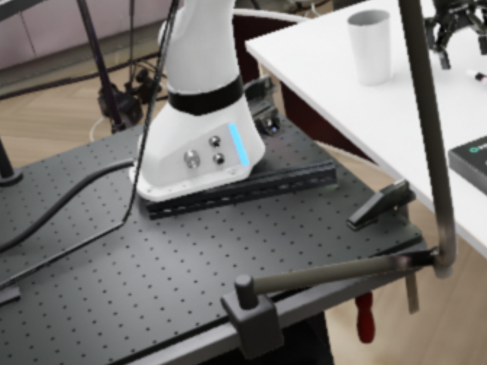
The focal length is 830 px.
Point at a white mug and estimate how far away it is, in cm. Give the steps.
Position in the image: (370, 28)
Opposite edges: (366, 10), (379, 85)
Apparent size = √((379 − 366)² + (85 − 10)²) = 76 px
True size ≈ 14.7 cm
Distance = focal length × true size ÷ apparent size = 830 × 14.7 ÷ 76 = 160.5 cm
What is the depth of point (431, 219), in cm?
250.7
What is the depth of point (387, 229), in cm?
117.1
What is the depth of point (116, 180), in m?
1.443
